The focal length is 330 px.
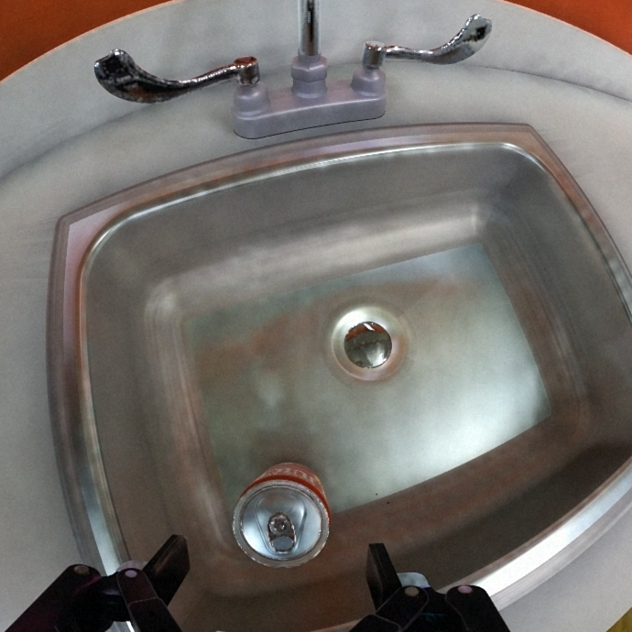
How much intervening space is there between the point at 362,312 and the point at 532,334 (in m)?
0.189

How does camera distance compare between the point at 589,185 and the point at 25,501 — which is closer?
the point at 25,501

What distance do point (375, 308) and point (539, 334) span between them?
18.4 centimetres

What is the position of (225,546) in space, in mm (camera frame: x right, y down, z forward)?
(-76, 196, 229)

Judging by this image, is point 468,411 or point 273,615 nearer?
point 273,615

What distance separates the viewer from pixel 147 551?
159mm

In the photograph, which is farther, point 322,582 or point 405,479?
point 405,479

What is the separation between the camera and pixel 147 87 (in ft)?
0.542

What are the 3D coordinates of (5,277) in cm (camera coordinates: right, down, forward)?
(-26.8, -3.3, 19.6)

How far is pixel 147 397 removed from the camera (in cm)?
24.7

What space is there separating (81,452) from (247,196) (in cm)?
21.6

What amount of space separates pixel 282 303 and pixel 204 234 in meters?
0.096

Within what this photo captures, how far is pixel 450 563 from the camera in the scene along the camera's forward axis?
16.4 centimetres

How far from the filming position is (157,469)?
0.221 meters

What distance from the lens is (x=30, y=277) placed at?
19.6cm

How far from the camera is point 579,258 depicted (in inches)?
9.66

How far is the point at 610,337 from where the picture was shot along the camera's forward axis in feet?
0.737
